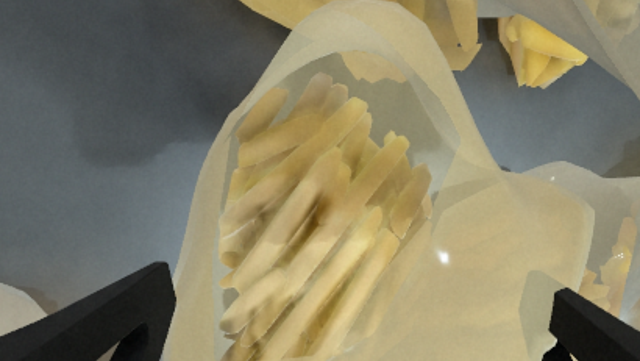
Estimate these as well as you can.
Does aligning the hand with pixel (298, 113) involve moving right?
=> no
Exercise: find the lateral displacement from the fingertips to pixel (216, 94). I need it in millimetres.
=> left: 54 millimeters
Along the gripper's pointing direction, how far is the fingertip plane from pixel (298, 113)? I need it in millimetres.
=> 51 millimeters
Along the tool's pointing axis, how far past the tip is pixel (216, 94)? I need it in millimetres.
=> 82 millimeters
